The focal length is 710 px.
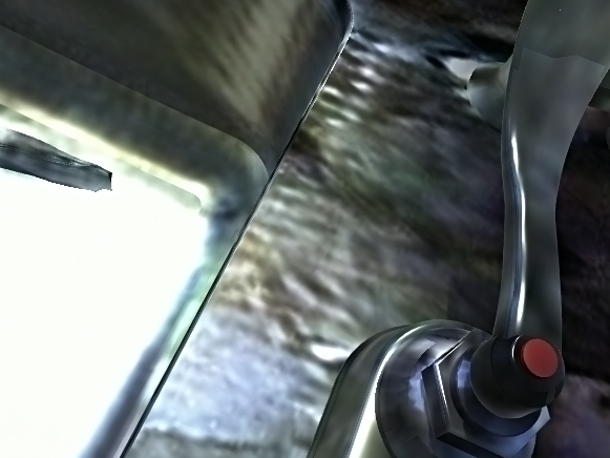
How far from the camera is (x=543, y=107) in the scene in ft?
0.564

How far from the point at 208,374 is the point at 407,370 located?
5.4 cm

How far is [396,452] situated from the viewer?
0.168 meters

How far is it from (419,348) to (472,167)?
90mm

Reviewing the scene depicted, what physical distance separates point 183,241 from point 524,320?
24.6cm

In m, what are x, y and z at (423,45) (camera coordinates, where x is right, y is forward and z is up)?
(0.045, 0.265, 0.069)

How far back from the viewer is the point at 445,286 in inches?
8.69

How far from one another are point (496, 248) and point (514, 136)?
0.070 meters

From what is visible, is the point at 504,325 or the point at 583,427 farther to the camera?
the point at 583,427

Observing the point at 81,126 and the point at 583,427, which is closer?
the point at 583,427

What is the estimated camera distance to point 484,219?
23.6 centimetres

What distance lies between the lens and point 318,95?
24.2cm

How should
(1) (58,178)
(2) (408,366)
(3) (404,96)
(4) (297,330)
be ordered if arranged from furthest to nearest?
1. (1) (58,178)
2. (3) (404,96)
3. (4) (297,330)
4. (2) (408,366)

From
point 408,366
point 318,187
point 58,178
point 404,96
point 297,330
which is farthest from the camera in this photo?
point 58,178

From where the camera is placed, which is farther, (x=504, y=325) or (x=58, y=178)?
(x=58, y=178)

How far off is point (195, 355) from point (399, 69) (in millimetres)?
128

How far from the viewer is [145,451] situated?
0.179m

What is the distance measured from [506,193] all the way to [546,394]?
1.92 inches

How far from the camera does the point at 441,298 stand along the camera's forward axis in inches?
8.60

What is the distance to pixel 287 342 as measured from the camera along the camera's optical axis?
20.0 centimetres

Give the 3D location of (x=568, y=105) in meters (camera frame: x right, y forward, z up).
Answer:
(0.066, 0.173, 0.031)

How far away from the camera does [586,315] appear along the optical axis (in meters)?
0.229

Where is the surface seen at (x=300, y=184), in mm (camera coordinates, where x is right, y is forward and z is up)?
(-1, 224, 14)
